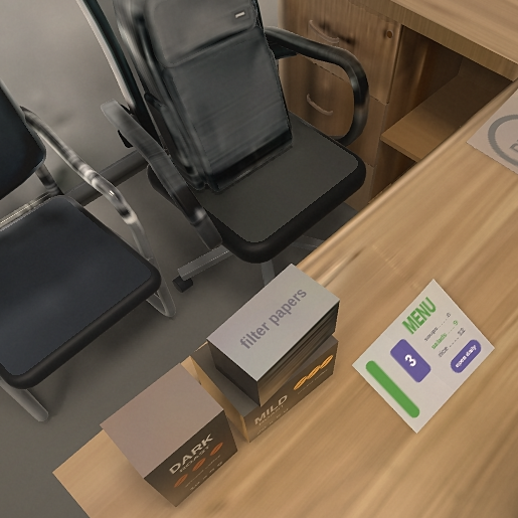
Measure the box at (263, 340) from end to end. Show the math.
Actual span ≈ 14.8 cm
Edge pixels: (227, 379), (319, 284)
Apparent span = √((319 - 227)² + (379 - 284)²) = 132 px
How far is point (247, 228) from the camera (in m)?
1.248
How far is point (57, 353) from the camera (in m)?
1.118
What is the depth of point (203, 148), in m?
1.201
